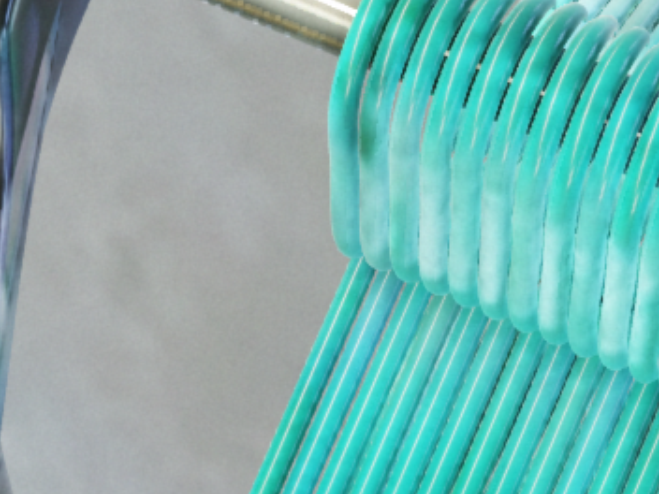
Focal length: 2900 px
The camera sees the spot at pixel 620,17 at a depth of 97.0 cm.
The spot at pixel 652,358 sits 79.9 cm from the camera.
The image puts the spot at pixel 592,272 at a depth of 77.7 cm.
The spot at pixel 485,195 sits 77.2 cm from the camera.
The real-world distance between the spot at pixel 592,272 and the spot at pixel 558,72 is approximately 5.8 cm.
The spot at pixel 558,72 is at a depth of 75.5 cm.
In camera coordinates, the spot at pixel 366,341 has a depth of 85.4 cm.
